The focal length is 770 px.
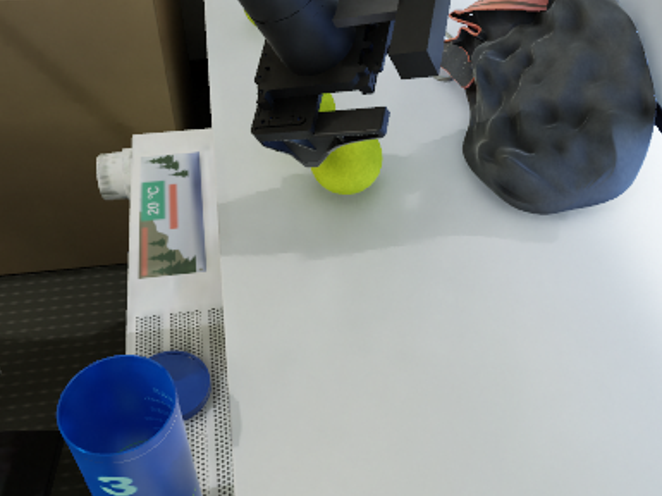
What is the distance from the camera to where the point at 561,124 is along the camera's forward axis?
702mm

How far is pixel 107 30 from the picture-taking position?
4.135 ft

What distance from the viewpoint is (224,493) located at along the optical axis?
68.0 cm

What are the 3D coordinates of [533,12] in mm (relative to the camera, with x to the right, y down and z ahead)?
(210, -243, 792)

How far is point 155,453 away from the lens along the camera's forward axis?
49.5 cm

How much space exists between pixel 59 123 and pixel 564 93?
968mm

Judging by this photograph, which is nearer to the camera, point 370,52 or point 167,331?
point 370,52

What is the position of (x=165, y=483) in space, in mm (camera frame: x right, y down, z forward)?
(-112, 159, 525)

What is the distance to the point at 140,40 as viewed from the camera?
4.203 ft

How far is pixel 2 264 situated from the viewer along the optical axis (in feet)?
5.263

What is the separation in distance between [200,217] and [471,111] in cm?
34.6

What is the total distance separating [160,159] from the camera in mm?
986

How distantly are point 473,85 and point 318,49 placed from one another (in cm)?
32.6

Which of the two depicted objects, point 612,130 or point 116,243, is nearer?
point 612,130

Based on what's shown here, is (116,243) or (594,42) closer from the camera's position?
(594,42)

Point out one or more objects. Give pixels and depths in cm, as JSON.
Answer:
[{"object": "blue tennis ball tube", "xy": [102, 409], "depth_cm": 55.5}]

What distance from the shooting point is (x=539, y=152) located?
68.5 cm

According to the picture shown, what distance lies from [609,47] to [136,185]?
56.5cm
